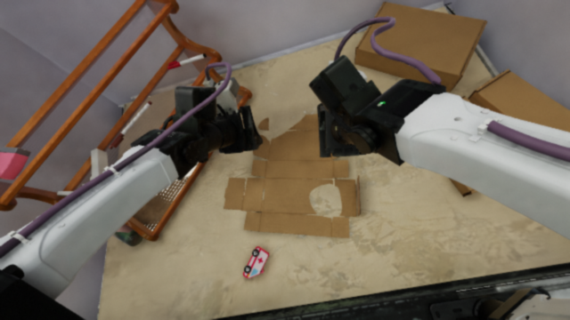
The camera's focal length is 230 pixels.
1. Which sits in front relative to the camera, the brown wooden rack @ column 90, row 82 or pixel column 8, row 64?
brown wooden rack @ column 90, row 82
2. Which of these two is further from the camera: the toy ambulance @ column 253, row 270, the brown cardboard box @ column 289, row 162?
brown cardboard box
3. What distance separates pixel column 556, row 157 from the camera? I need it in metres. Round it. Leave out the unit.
0.14
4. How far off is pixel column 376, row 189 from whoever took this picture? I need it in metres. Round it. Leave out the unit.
0.55
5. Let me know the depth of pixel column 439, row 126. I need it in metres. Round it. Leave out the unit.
0.19
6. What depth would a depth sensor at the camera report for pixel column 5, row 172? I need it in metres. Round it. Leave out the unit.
0.38
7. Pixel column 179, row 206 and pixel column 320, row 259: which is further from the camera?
pixel column 179, row 206
